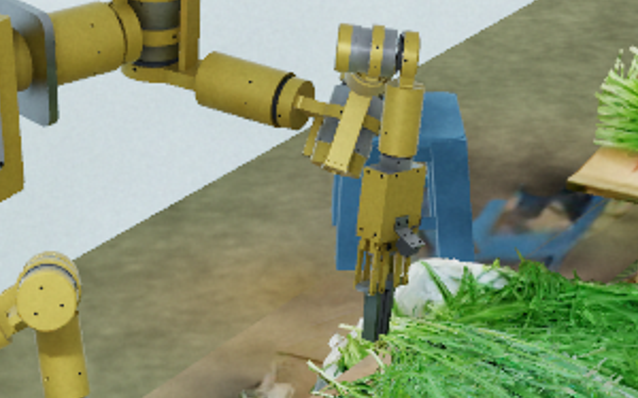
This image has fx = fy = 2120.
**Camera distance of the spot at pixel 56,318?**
2.19 m

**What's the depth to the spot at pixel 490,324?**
3.61 m

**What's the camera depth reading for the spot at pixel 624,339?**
3.50 m

